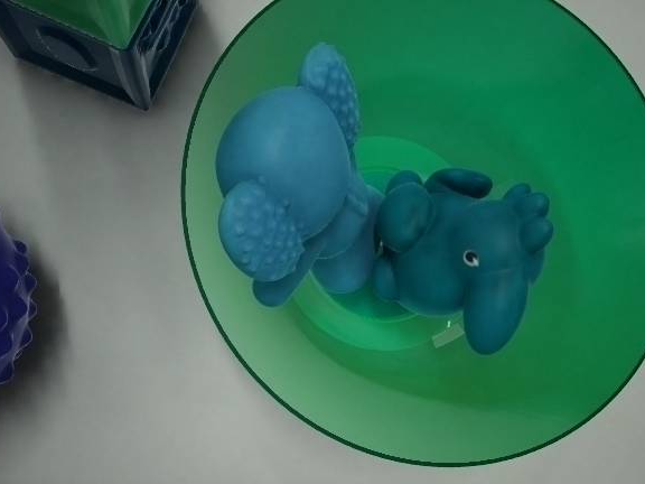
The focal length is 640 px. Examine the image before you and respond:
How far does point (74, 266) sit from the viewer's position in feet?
0.802

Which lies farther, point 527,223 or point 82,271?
point 82,271

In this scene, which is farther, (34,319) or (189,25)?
(189,25)

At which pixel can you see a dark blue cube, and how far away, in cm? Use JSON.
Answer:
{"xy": [108, 74], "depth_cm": 24.0}

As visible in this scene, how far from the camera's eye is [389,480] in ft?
0.815

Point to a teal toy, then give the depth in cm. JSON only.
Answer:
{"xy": [436, 273], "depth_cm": 21.2}

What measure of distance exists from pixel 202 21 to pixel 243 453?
17.4 centimetres

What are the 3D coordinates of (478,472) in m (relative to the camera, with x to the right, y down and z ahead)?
(0.063, 0.093, 0.255)

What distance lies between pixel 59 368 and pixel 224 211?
112mm

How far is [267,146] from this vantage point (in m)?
0.175

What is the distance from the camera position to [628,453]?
26.6 centimetres

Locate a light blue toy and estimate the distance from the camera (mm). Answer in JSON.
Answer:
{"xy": [287, 182], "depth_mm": 177}

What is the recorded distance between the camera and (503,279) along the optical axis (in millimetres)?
194

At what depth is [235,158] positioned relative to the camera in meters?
0.177

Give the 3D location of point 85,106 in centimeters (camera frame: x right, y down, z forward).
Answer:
(-9.2, -5.3, 25.5)

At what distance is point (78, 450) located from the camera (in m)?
0.234

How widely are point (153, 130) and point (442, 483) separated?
181mm

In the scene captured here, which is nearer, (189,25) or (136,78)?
(136,78)

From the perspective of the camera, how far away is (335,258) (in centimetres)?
22.5

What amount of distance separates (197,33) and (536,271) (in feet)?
0.551
